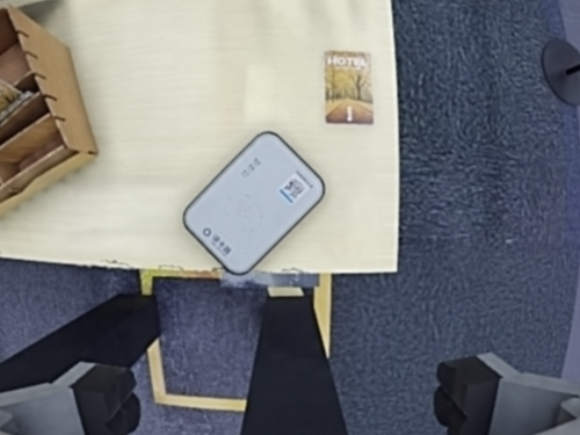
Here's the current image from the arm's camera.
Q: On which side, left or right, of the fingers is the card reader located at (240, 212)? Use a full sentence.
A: The card reader is positioned to the gripper's left.
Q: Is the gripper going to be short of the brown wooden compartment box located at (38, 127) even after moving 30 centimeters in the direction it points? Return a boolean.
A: false
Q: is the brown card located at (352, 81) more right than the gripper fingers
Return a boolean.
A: true
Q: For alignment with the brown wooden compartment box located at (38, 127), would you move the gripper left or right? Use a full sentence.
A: To bring the tool in line with the brown wooden compartment box located at (38, 127), nudge it left.
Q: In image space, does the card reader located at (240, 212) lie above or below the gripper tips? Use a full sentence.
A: In the image, the card reader located at (240, 212) is above the gripper tips.
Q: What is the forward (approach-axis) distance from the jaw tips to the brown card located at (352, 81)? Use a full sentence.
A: The remaining forward travel before the fingers are even with the brown card located at (352, 81) is 29.4 centimeters.
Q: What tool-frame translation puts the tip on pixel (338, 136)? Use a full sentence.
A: For the jaws to reach pixel (338, 136), they need to travel 5.4 centimeters right, 11.9 centimeters up and 29.7 centimeters forward.
